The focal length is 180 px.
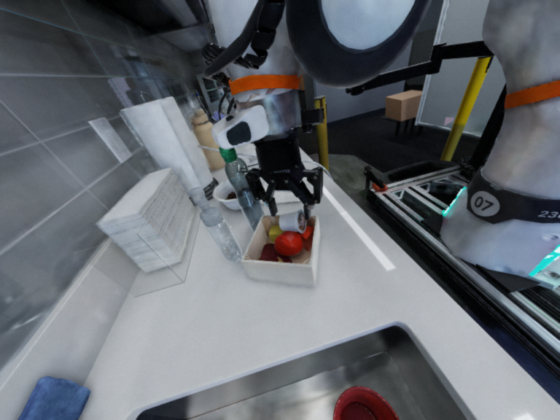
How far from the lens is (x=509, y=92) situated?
227mm

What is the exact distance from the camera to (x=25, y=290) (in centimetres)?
26.4

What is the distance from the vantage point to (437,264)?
363mm

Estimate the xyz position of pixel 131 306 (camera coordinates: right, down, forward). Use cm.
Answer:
(-31.0, 20.2, 38.1)

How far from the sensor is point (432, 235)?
1.268ft

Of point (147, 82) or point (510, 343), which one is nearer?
point (510, 343)

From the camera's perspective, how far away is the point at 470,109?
1184 millimetres

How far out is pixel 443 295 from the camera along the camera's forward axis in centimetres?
28.5

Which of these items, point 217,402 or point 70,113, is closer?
point 217,402

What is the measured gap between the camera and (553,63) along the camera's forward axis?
188 mm

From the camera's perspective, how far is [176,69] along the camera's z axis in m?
1.351

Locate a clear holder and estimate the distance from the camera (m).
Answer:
[152, 271], 0.364 m

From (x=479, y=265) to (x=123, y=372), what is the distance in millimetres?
607

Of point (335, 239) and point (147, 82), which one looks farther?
point (147, 82)

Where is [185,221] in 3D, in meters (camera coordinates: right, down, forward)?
(-0.276, 0.033, 0.534)

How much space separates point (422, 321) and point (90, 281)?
22.25 inches

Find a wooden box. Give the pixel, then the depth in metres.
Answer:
(297, 273), 0.320 metres

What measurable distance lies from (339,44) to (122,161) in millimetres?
630

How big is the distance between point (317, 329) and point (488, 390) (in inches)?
7.60
